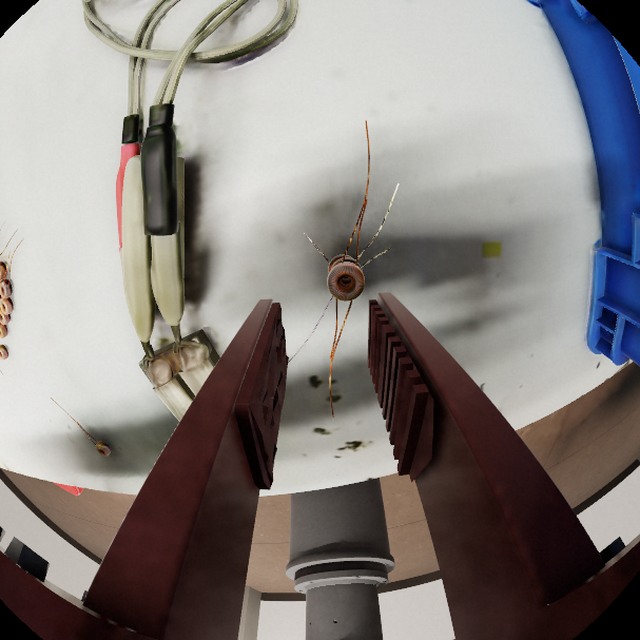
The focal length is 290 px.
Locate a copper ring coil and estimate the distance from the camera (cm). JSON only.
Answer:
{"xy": [354, 292], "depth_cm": 9.8}

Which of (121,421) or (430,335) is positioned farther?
(121,421)

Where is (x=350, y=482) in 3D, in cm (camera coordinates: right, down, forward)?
(2.3, 11.5, 18.1)

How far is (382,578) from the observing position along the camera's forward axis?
0.27 m

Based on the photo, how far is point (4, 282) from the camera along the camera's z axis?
108mm

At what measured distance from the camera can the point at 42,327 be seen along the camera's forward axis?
5.04 inches

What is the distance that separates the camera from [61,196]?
9.9cm

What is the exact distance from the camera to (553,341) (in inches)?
5.56

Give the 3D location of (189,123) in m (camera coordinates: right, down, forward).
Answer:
(-0.055, -0.084, 0.093)

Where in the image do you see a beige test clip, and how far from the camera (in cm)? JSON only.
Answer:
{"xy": [133, 202], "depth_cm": 8.2}

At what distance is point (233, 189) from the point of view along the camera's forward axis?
10.7 cm

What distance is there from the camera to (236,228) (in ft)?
0.37

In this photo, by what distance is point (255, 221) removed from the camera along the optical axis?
0.370 feet

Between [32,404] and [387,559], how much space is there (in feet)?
1.47

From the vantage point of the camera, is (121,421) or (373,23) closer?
(373,23)

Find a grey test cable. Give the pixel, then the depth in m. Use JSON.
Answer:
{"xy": [168, 57], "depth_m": 0.065}

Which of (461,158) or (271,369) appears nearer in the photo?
(271,369)

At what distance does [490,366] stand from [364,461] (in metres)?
0.10

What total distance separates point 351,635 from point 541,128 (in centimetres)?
48.0

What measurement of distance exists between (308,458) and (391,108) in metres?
0.20
